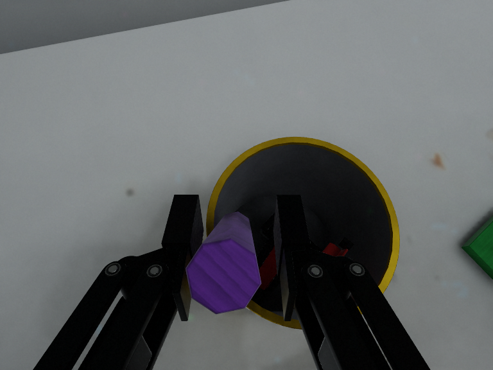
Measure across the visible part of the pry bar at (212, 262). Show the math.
True size: about 1.4 cm
Edges: (186, 266), (256, 258)
Size in the image = sqrt((256 - 186)^2 + (266 - 258)^2) = 70 px
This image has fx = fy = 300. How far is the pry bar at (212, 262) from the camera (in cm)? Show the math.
Depth = focal length * true size / size in the image = 300 * 1.4 / 70 = 6.0 cm
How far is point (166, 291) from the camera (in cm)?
8.1
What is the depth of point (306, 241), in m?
0.082
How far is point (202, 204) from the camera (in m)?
0.200
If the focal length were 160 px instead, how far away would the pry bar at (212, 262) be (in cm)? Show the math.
Depth = focal length * true size / size in the image = 160 * 1.4 / 70 = 3.2 cm
